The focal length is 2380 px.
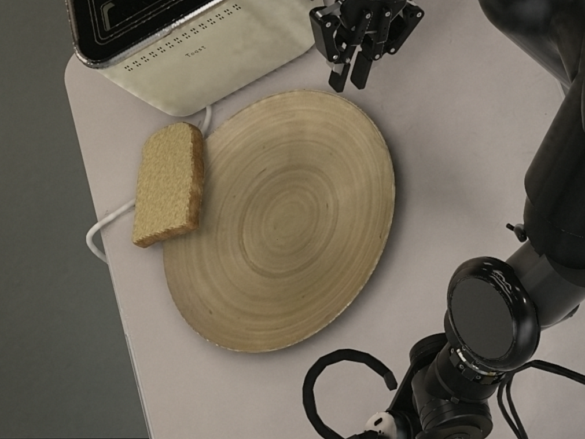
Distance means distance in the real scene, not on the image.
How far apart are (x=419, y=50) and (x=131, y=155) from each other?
394 millimetres

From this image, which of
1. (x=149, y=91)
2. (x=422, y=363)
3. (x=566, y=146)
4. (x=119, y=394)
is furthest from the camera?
(x=119, y=394)

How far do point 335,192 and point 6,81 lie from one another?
5.050 ft

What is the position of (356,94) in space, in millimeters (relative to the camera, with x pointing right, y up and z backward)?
(71, 138, -2625)

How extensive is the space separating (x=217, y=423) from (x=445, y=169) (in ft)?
1.218

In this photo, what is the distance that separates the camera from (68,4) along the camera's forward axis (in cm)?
267.4

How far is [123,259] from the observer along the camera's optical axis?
273.7cm

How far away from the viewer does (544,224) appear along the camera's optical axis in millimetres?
1880

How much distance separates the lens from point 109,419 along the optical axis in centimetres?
364.1

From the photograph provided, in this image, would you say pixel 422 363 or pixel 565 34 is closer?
pixel 565 34

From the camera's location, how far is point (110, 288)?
3.728 m

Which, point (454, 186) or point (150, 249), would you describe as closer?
point (454, 186)

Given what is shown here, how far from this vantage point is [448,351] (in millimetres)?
2039

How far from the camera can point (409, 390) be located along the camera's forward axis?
2131 mm

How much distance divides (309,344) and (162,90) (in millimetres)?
351

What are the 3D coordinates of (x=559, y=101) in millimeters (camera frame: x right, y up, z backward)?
(277, 123, -2471)

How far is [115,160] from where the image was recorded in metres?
2.795

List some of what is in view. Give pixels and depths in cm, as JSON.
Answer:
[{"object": "beige round plate", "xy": [316, 157], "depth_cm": 261.3}, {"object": "bread", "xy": [172, 174], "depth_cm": 267.7}]
